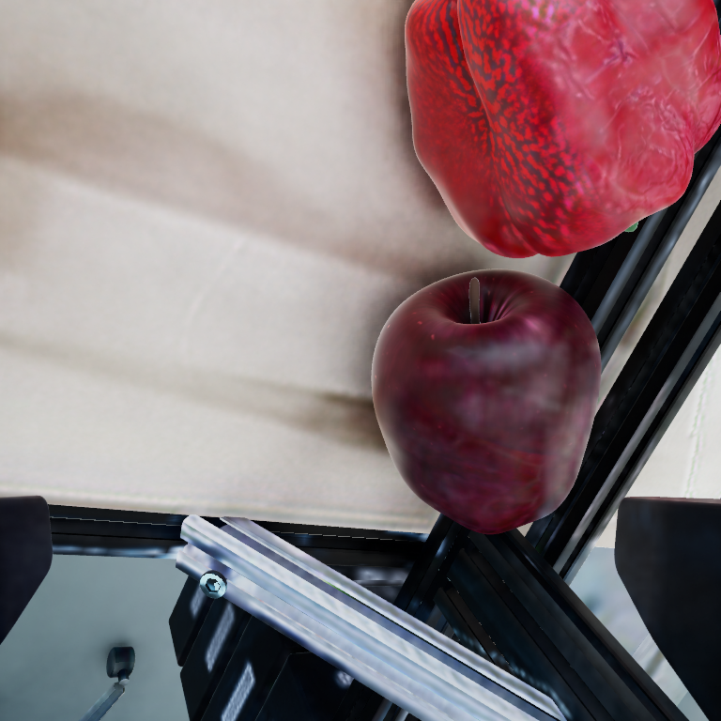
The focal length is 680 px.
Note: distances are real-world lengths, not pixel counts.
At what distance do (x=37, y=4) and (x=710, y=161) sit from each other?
0.662 ft

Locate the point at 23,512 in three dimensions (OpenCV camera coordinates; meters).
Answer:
(-0.044, 0.020, 0.088)

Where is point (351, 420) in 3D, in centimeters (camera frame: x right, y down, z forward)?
(-0.3, 2.1, 23.9)

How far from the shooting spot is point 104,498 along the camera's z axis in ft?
0.700

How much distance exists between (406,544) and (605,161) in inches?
7.56

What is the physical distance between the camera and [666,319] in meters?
0.272

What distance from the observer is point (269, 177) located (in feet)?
0.615

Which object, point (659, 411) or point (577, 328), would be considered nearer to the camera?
point (577, 328)

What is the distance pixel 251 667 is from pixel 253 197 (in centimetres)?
28.6

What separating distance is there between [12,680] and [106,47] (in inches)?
57.34

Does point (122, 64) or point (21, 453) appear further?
point (21, 453)

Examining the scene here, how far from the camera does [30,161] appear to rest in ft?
0.532

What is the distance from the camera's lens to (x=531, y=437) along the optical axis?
0.596ft

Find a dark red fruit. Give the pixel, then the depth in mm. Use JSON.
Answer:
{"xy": [489, 366], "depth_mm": 176}

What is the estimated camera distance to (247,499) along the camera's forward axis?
23.7 cm

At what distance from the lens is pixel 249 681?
37.2cm

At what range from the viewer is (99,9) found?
0.505 ft

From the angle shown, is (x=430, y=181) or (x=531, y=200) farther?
(x=430, y=181)
